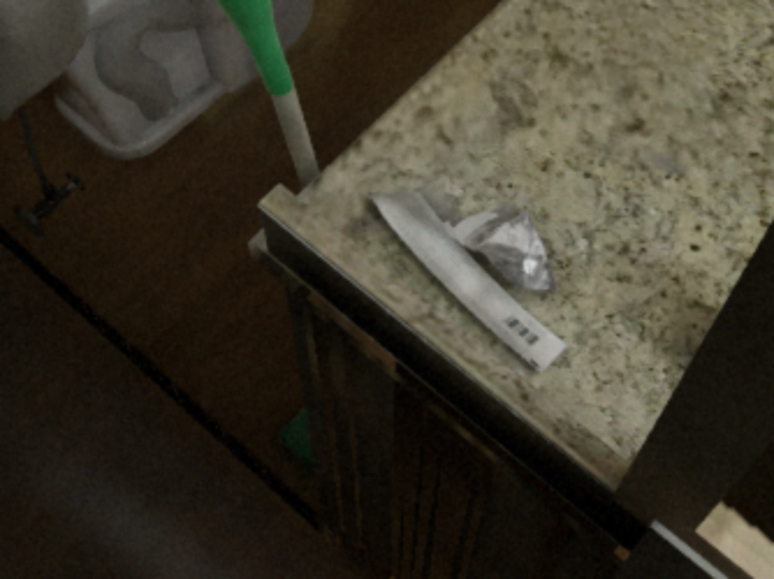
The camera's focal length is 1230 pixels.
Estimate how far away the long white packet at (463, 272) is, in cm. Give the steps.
True span ≈ 17.7 cm
Endpoints: (386, 192), (551, 363)
Apparent span = sqrt((551 - 386)^2 + (363 - 192)^2) = 238 px
Distance = focal length * true span / apparent span = 1230 * 17.7 / 238 = 91.5 cm
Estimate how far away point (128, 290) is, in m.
1.809
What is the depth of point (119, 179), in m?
1.905
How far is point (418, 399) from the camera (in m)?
0.922
